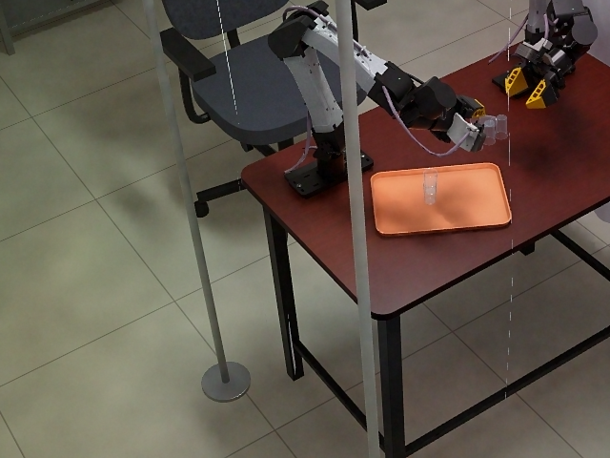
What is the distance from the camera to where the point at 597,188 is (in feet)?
7.996

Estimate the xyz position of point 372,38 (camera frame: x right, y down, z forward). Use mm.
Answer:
(267, -754, 4325)

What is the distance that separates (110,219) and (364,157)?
135.0 centimetres

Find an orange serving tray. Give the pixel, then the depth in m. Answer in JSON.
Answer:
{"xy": [397, 199], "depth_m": 2.462}

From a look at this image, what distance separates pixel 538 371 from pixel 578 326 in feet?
1.258

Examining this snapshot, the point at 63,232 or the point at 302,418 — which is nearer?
the point at 302,418

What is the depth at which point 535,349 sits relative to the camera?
3.069 meters

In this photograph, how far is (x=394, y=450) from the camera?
2590 millimetres

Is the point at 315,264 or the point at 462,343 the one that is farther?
the point at 315,264

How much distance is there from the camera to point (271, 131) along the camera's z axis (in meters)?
3.144

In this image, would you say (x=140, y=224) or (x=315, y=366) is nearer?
(x=315, y=366)

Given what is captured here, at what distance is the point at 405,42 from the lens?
428.4 cm

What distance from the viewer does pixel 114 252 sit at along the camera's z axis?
3.521 meters

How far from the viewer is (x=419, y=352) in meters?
3.097

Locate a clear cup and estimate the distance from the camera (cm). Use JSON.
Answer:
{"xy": [428, 184], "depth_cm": 243.3}

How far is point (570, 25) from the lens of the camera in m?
2.365

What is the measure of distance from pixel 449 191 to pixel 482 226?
5.72 inches

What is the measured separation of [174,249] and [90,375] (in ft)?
1.800

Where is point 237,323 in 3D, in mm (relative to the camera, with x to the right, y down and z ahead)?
(-200, 282, 3240)
